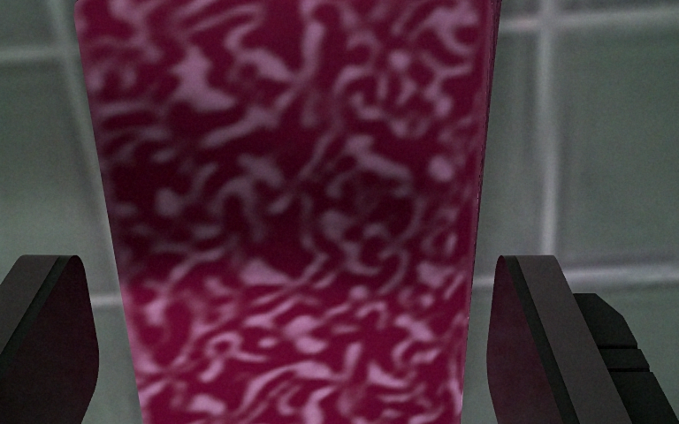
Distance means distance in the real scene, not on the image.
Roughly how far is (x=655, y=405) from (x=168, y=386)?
0.279 ft

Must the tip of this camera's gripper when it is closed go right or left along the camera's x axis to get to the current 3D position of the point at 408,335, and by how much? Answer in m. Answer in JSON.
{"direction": "right", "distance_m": 0.018}

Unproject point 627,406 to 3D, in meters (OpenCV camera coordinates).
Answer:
(0.030, 0.021, 0.086)

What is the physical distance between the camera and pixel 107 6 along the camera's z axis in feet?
0.362

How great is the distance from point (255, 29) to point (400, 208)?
0.035 m

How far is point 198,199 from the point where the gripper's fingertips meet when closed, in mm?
26

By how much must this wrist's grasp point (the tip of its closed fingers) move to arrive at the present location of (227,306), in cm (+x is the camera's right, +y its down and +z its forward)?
(-1.2, 0.1, 2.3)

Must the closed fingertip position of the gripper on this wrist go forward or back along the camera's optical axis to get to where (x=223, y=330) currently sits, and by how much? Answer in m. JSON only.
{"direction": "forward", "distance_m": 0.026}

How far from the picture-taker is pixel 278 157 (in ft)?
0.398

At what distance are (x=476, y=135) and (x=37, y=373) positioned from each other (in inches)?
2.66

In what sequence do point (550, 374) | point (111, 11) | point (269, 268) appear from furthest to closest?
point (269, 268) → point (111, 11) → point (550, 374)

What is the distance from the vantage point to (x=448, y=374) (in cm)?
14.1

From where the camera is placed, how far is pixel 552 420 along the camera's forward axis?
8.2 cm

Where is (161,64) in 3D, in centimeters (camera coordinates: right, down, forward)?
(-2.5, -2.1, 11.4)

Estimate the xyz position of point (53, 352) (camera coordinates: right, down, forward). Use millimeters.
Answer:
(-35, 17, 99)

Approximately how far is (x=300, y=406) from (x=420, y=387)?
2.2 cm

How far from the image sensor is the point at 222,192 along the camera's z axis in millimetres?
124

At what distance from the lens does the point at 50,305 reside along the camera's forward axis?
9.8 centimetres

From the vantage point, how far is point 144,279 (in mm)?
132

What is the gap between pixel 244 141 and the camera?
120mm

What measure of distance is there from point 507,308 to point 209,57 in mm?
53

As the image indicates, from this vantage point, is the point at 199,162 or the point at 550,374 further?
the point at 199,162

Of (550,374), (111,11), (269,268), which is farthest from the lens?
(269,268)

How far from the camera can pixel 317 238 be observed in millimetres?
128

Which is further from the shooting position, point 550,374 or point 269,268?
point 269,268

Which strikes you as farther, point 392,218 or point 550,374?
point 392,218
